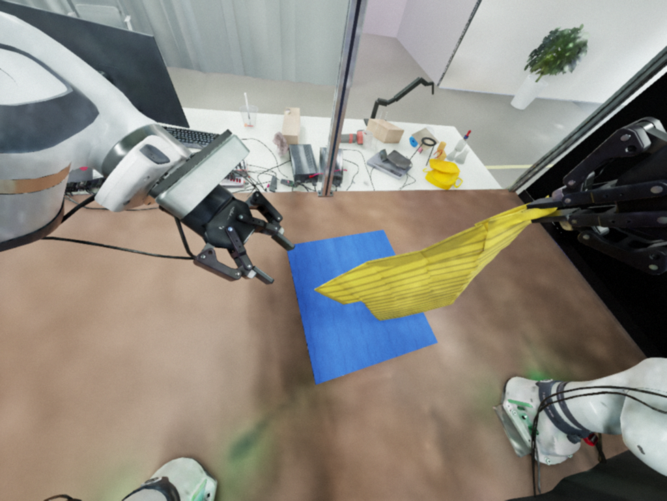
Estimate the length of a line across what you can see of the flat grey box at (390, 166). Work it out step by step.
True span ≈ 23.0 cm
Edge pixels: (370, 157), (406, 174)
Span in pixels = √((406 - 370)² + (174 - 157)²) = 40 px
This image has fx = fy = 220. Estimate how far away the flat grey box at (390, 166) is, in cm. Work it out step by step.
Depth = focal length × true span / span in pixels = 220 × 23.0 / 40 = 126.5 cm
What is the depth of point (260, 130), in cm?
131.1
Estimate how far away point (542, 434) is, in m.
0.64
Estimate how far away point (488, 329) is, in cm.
85.8
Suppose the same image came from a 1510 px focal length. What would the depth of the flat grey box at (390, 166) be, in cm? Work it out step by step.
Depth = focal length × true span / span in pixels = 1510 × 23.0 / 40 = 868.2 cm
